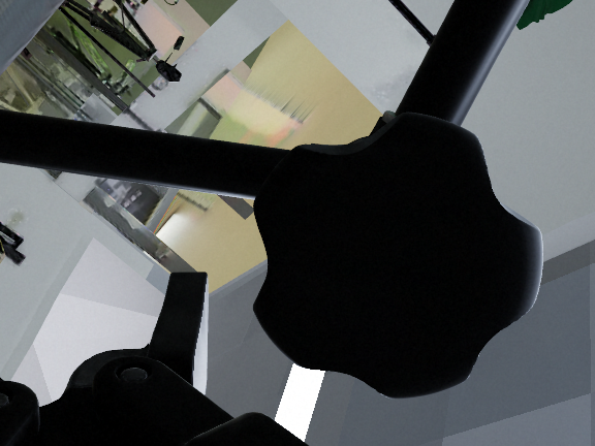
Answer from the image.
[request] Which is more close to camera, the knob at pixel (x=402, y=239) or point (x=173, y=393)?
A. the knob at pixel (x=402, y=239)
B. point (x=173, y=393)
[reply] B
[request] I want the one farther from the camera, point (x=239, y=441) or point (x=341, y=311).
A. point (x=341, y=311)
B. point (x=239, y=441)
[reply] A
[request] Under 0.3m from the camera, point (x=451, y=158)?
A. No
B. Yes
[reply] B
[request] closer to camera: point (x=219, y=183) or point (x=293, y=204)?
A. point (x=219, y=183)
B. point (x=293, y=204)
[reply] B
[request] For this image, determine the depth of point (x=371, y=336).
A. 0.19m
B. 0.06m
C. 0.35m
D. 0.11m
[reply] A
